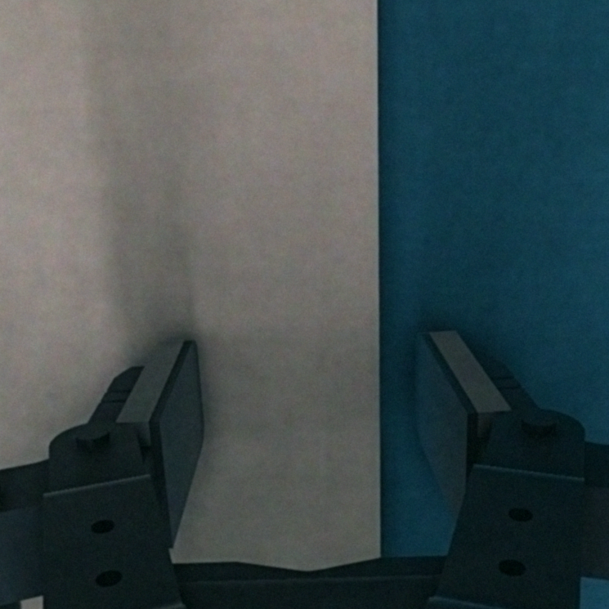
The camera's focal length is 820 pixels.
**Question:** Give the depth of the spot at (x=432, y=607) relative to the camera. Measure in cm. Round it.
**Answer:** 7 cm.

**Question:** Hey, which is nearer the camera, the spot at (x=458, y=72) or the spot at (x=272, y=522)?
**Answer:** The spot at (x=458, y=72).

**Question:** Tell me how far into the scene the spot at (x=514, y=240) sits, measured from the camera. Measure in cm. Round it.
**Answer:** 15 cm.

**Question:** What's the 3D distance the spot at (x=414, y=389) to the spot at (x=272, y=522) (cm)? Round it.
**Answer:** 4 cm.

